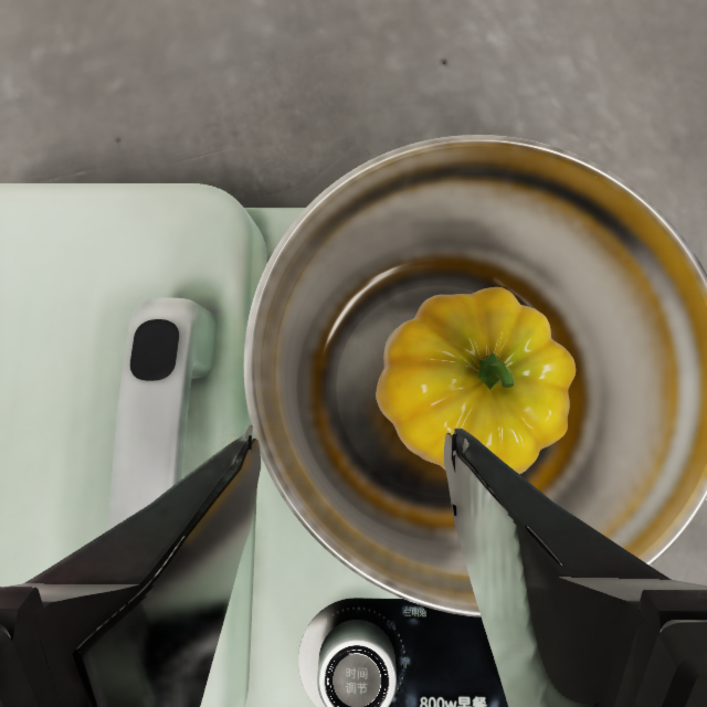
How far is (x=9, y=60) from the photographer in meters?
0.352

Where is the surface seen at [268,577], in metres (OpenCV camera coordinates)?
(-0.039, 0.103, 0.236)

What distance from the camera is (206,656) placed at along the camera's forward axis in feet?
0.300

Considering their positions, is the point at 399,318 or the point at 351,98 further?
the point at 351,98

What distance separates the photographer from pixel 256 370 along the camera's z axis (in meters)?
0.172

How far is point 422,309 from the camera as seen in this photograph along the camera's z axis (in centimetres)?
22.0

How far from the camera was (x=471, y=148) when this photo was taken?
7.21 inches

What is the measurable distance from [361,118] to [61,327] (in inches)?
8.97

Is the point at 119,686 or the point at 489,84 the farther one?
the point at 489,84

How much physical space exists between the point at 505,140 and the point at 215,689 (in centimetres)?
23.1

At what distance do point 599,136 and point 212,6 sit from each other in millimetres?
278

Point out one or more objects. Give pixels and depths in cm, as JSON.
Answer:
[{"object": "yellow pumpkin", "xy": [492, 387], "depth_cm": 19.7}]

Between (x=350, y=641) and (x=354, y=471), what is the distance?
72mm

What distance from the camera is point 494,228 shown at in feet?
0.761

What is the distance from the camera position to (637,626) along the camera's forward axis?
54 millimetres

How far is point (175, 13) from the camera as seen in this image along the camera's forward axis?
1.170ft

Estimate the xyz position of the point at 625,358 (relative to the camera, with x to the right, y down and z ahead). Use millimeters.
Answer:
(114, 2, 216)

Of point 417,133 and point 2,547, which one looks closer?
point 2,547
